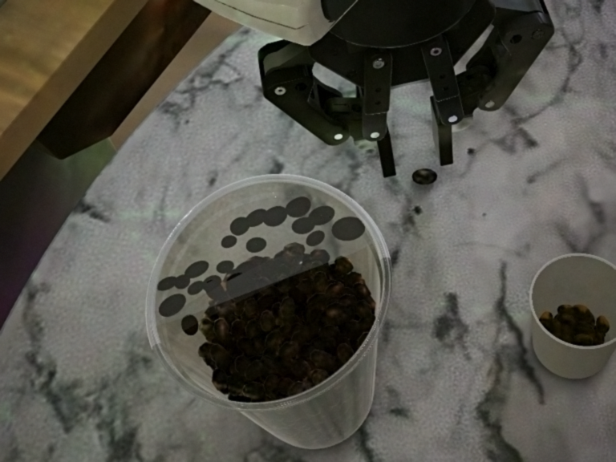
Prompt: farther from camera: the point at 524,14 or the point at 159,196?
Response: The point at 159,196

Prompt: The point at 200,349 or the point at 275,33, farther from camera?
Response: The point at 200,349

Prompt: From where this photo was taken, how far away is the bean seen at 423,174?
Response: 46.8 cm

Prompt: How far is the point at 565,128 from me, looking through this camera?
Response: 47.3 cm

